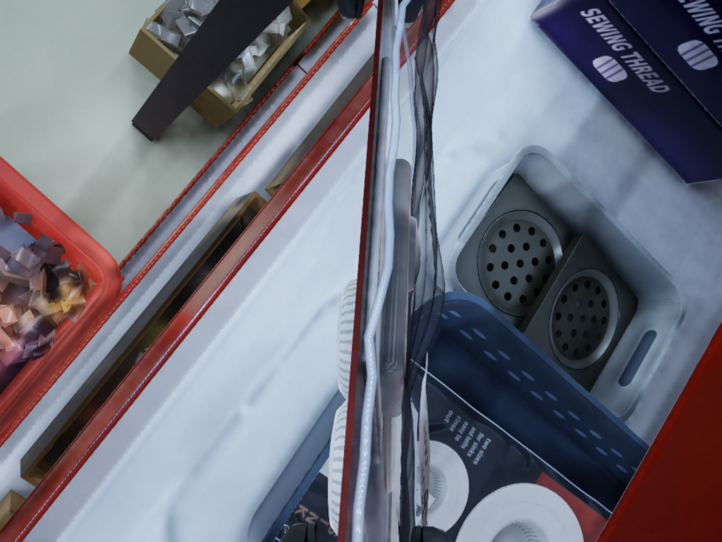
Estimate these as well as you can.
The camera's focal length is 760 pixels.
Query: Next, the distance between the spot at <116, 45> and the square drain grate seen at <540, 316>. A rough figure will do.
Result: 33 inches.
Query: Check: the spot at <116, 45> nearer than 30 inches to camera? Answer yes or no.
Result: No.
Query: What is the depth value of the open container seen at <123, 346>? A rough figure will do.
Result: 29 inches.
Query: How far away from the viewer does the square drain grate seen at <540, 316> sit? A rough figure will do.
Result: 22 inches.
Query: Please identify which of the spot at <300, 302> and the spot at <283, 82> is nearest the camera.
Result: The spot at <300, 302>.
